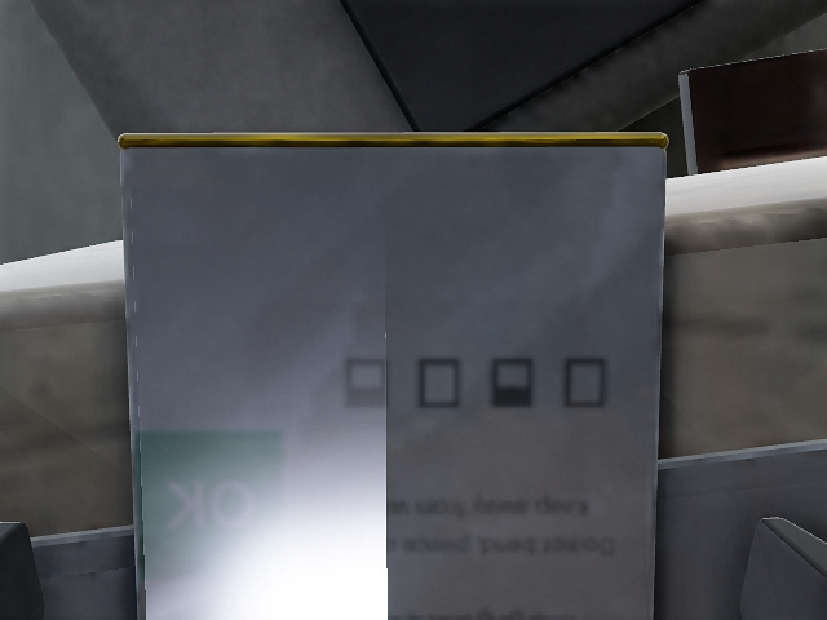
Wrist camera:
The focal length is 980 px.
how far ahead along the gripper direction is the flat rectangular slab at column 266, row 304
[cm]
1.6
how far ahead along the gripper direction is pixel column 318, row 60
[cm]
38.9
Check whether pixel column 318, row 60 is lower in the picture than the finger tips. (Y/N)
N.
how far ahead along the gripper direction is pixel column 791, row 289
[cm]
2.3
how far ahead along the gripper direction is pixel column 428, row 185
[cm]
2.3
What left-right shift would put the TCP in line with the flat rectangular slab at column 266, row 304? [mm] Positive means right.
-15
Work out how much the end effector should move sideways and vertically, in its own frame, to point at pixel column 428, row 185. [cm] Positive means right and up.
0.4, 3.8
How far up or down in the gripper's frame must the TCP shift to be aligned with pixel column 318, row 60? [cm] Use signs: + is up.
-3.3
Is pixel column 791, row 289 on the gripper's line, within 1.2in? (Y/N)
N.
